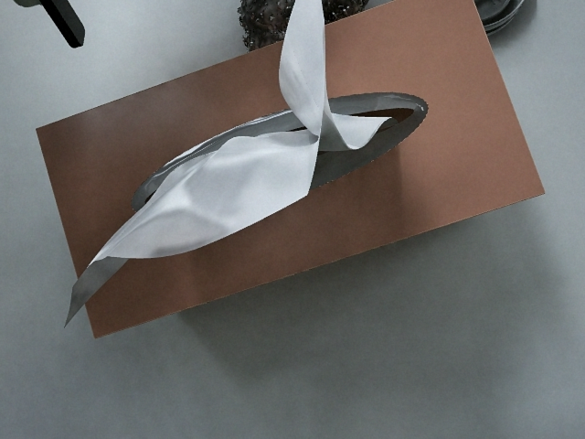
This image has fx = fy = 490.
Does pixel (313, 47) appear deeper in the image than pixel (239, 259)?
no
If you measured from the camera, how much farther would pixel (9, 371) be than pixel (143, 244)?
The depth of pixel (9, 371) exceeds that of pixel (143, 244) by 0.235 m.
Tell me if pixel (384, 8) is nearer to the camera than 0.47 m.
yes
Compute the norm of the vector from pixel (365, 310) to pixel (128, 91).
A string stretched from pixel (365, 310) to pixel (128, 91) would measure 0.248 m.
